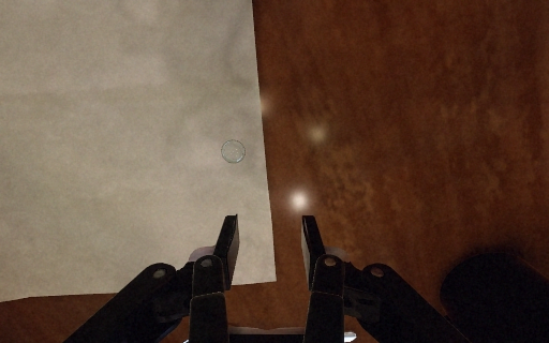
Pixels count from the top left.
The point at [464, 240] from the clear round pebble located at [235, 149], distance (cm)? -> Approx. 20.9 cm.
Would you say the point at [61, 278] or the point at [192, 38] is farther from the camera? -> The point at [61, 278].
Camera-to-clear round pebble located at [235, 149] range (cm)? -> Approx. 19.0 cm.
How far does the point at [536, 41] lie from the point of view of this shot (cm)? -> Approx. 17.5 cm.
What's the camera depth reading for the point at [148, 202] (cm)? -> Approx. 21.2 cm.
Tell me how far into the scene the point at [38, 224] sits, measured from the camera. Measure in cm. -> Approx. 21.9 cm.
